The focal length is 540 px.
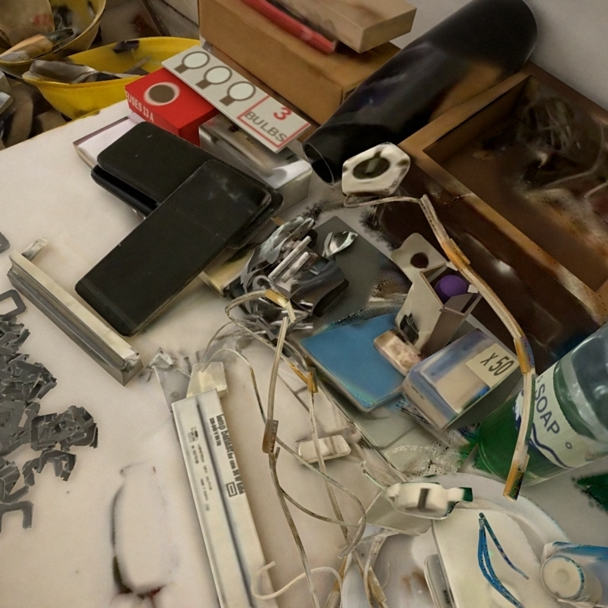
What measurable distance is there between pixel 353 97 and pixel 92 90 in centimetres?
33.7

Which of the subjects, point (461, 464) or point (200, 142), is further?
point (200, 142)

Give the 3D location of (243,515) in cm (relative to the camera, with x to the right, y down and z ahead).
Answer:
(-4.0, 14.0, 35.5)

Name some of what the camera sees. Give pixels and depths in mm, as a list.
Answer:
- blue tray [353,361]: 418 mm
- light fitting channel [61,310]: 427 mm
- white ballast box [235,579]: 336 mm
- black slab [167,265]: 444 mm

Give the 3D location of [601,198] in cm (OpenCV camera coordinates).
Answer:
(26.1, -9.3, 47.3)

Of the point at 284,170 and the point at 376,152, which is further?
the point at 284,170

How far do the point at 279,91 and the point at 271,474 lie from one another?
0.392 m

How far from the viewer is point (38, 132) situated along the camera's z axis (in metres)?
0.703

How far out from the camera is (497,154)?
0.499m

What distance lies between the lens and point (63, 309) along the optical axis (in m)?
0.425

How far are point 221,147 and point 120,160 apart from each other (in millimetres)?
92

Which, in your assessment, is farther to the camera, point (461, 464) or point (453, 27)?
point (453, 27)

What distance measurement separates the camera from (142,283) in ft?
1.449

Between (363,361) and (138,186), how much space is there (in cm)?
24.7

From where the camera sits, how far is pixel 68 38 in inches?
35.37

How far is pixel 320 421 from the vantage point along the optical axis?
16.39 inches

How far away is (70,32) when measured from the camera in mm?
856

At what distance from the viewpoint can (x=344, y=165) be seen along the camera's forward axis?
1.140ft
